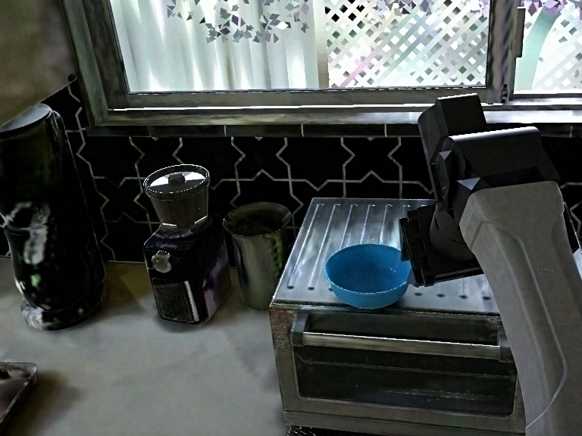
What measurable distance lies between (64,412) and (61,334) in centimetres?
22.0

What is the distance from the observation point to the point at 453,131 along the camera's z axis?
0.55m

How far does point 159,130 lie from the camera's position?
1.26m

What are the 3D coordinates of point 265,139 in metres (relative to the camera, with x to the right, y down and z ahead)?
(-0.049, -0.150, 1.224)

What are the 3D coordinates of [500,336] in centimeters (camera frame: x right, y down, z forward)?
(25.0, 14.2, 76.5)

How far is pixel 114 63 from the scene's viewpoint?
1.28 meters

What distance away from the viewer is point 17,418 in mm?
1064

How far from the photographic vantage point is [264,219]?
4.155 ft

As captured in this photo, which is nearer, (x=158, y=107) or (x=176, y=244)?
(x=176, y=244)

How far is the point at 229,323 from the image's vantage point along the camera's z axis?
4.036ft

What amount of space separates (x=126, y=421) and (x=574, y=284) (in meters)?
0.81

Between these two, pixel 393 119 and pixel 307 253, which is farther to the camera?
pixel 393 119

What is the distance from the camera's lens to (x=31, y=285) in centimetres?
121.7

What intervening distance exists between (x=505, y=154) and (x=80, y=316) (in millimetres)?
1006

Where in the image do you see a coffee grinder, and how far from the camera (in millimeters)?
(179, 270), 1170 millimeters

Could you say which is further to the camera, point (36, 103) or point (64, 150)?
point (64, 150)

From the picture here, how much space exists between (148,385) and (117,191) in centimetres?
44.9

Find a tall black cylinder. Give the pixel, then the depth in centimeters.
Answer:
(46, 215), 117.9 centimeters

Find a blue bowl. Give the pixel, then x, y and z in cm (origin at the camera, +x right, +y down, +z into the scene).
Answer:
(380, 266), at (12.3, 6.7, 88.3)

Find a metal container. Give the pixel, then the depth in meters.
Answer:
(254, 272), 1.208 meters

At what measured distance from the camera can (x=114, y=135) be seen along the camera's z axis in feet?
4.22
